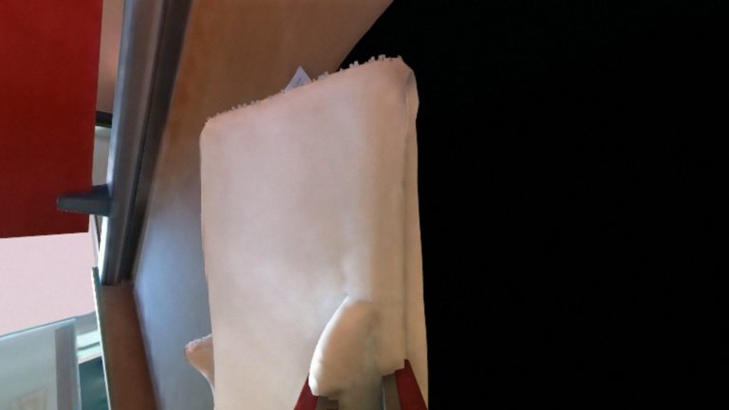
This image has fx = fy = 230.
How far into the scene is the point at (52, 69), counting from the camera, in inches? around 13.5 in
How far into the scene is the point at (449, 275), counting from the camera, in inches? around 4.7 in
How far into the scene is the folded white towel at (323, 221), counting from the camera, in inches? around 2.3 in
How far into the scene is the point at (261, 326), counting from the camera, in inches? around 2.9 in
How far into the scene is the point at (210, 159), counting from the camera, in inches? around 3.2 in
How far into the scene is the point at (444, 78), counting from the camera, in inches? around 4.7 in
